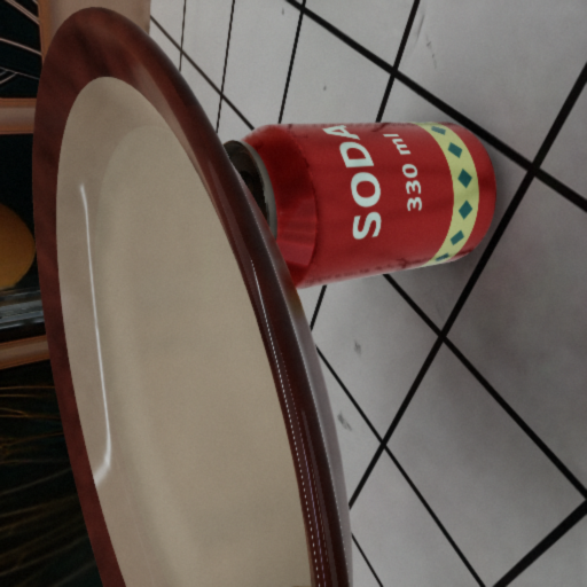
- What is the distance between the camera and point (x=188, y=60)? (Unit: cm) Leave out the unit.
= 52
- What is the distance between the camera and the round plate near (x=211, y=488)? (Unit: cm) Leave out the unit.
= 15
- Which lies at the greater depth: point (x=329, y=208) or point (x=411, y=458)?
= point (x=411, y=458)
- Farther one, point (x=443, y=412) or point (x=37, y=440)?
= point (x=37, y=440)
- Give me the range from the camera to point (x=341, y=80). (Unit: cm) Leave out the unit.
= 33
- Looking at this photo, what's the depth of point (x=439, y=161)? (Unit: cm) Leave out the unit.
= 22
